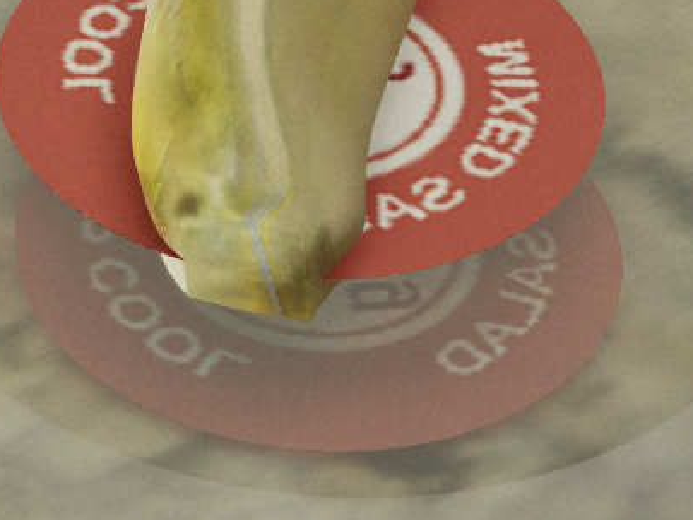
Input: Distance, the surface at column 16, row 74 to the surface at column 476, row 139? Use a full sentence.
Output: Measured point to point, the surface at column 16, row 74 and the surface at column 476, row 139 are 0.04 m apart.
Input: The surface at column 497, row 29 is how far from the camera? Use a full sentence.
Output: From the viewpoint of this photo, the surface at column 497, row 29 is 0.37 m away.
Input: What's the z-distance of the surface at column 28, row 5 from the camera? Use a full sentence.
Output: The photo places the surface at column 28, row 5 at a depth of 0.37 m.
Input: I'd like to know the distance between the surface at column 575, row 93 and the surface at column 353, row 118. Use a full sentence.
Output: The real-world distance between the surface at column 575, row 93 and the surface at column 353, row 118 is approximately 0.02 m.
Input: The surface at column 353, row 118 is how far from the camera? Use a full sentence.
Output: The photo places the surface at column 353, row 118 at a depth of 0.35 m.
